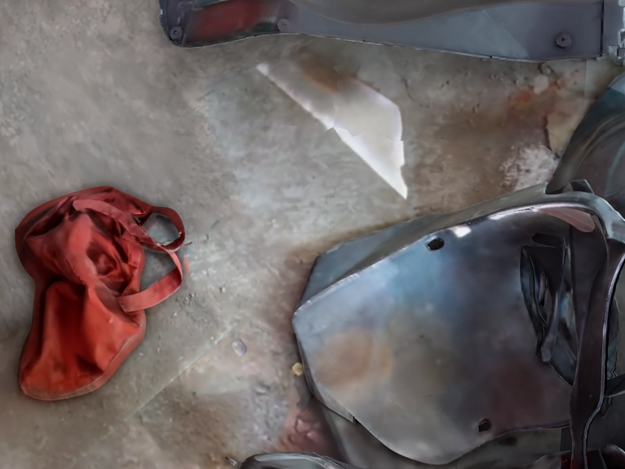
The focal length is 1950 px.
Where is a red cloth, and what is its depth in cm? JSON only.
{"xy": [81, 255], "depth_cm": 232.1}
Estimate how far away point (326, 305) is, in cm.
235.3
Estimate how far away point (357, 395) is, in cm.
236.7
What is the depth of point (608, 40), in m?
2.310
